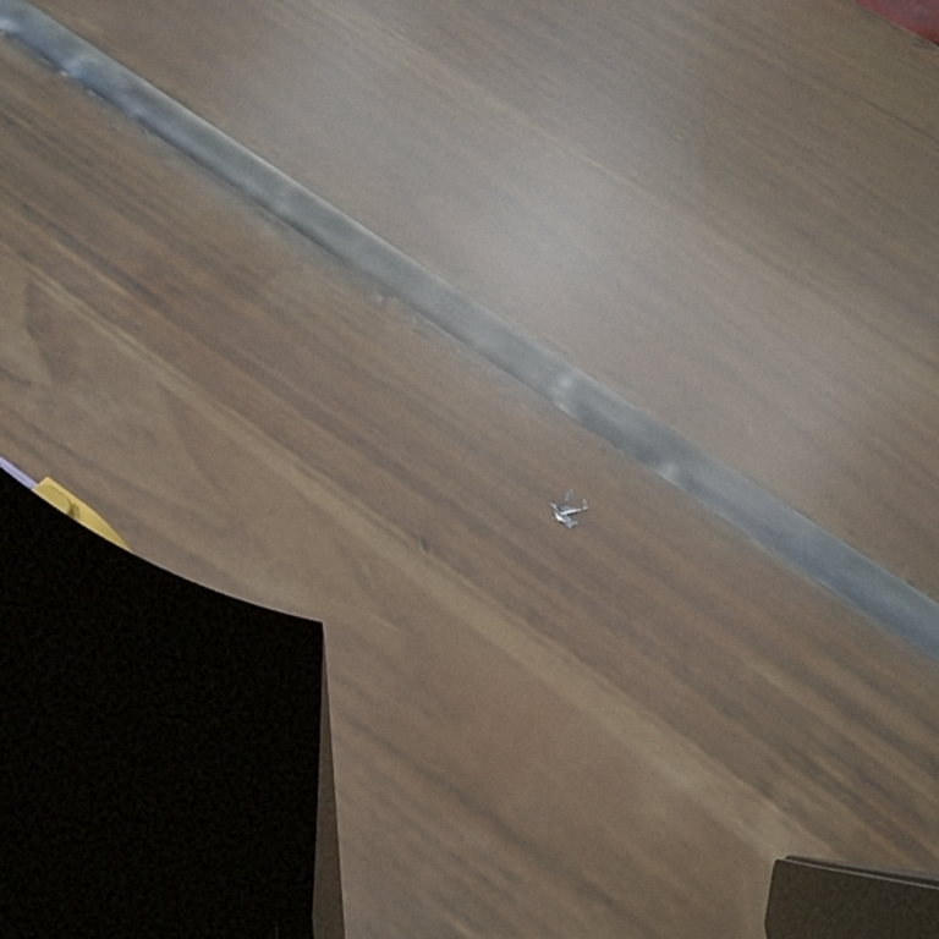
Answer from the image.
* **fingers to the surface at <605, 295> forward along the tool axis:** 251 mm.
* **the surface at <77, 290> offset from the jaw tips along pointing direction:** 224 mm.
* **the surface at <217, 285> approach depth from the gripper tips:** 233 mm.
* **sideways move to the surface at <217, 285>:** 79 mm left.
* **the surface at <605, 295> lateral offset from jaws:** 47 mm right.
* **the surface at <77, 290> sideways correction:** 121 mm left.
